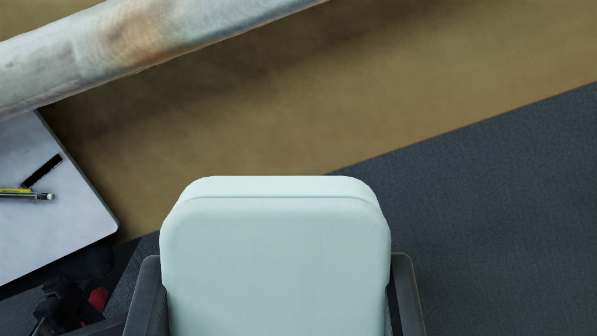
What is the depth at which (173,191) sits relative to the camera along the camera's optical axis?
0.604 meters

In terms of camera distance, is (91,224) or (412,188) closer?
(91,224)

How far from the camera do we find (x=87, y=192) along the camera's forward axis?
1.899ft

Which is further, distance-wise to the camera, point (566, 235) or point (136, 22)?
point (566, 235)

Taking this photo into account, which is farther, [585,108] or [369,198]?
[585,108]

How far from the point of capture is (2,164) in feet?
1.867

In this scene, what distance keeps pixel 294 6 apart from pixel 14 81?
23.8 cm

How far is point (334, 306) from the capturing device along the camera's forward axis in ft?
0.349

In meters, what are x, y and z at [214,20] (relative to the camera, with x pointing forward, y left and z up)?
(0.440, 0.065, 0.115)

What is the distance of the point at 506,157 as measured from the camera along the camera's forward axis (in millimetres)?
1326

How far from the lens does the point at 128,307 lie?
1.581 meters

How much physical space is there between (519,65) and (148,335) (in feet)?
1.649

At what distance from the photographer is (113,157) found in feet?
1.934

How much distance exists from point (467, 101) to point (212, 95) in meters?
0.246

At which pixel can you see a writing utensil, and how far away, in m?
[24, 195], 0.575 m

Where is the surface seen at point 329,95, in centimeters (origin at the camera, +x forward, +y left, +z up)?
(54.8, -3.0, 7.0)

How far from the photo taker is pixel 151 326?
0.325 ft
